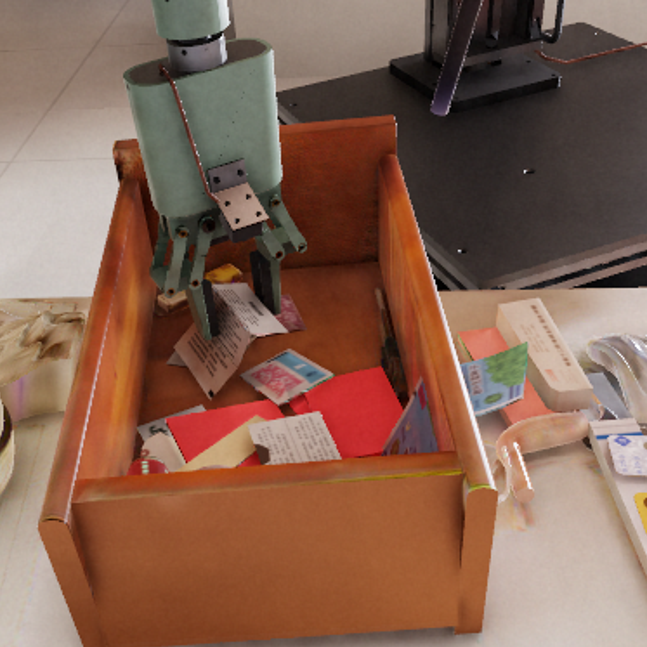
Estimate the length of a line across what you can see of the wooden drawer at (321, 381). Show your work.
Actual span ≈ 23.6 cm
Endpoints: (67, 399), (461, 372)
Span in the image = √((461 − 67)² + (399 − 372)²) = 395 px
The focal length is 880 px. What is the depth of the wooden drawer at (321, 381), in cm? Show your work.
Distance = focal length × actual span ÷ span in the image = 880 × 23.6 ÷ 395 = 52.6 cm
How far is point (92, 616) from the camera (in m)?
0.512
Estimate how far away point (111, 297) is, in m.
0.620
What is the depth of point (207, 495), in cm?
46.6
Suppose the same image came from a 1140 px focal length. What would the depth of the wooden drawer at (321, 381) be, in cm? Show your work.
Distance = focal length × actual span ÷ span in the image = 1140 × 23.6 ÷ 395 = 68.1 cm
